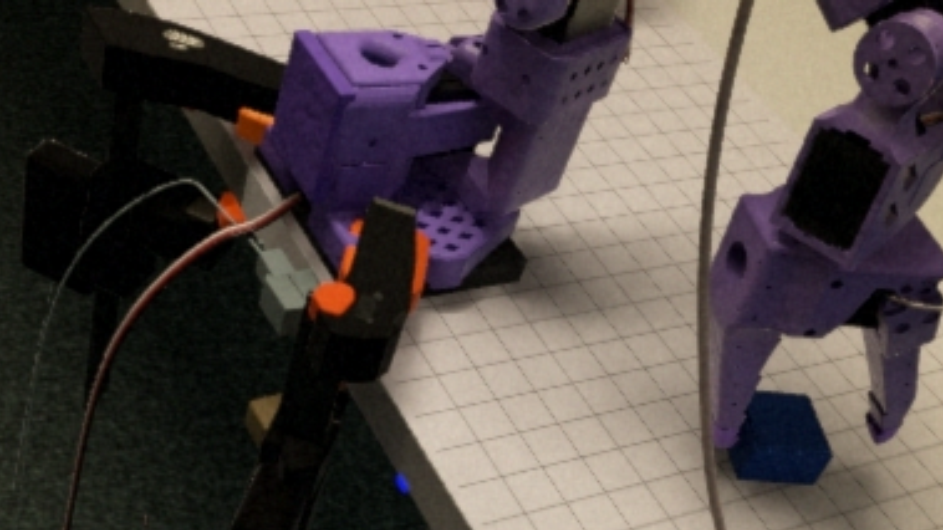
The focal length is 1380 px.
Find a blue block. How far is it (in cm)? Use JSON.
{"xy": [785, 431], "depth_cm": 51.2}
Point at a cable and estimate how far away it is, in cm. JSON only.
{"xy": [217, 240], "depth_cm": 56.1}
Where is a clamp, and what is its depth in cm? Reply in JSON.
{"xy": [302, 426], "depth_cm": 52.8}
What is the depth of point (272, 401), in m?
0.56
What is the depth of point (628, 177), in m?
0.64
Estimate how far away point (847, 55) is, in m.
0.77
